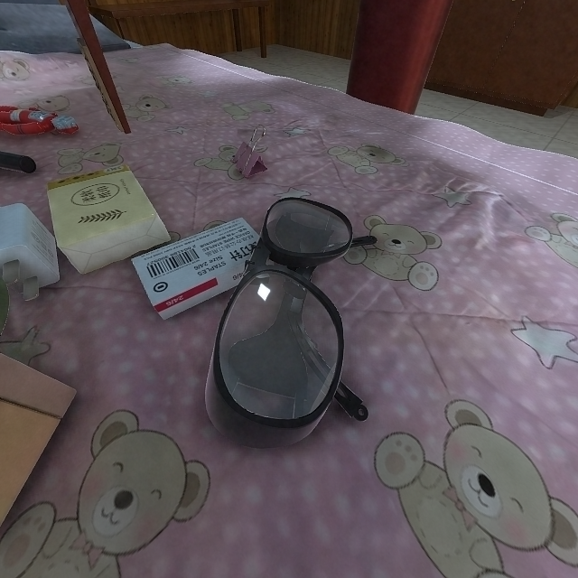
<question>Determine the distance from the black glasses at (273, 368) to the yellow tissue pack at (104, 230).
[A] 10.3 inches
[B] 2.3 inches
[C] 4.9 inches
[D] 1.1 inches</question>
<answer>C</answer>
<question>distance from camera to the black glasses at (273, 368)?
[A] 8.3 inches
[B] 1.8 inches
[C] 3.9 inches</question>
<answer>C</answer>
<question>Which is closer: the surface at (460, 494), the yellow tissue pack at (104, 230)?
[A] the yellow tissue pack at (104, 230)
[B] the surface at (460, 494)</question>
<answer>B</answer>
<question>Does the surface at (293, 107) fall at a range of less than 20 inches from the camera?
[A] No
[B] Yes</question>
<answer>B</answer>
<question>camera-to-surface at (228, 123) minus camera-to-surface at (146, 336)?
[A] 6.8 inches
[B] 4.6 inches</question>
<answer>A</answer>
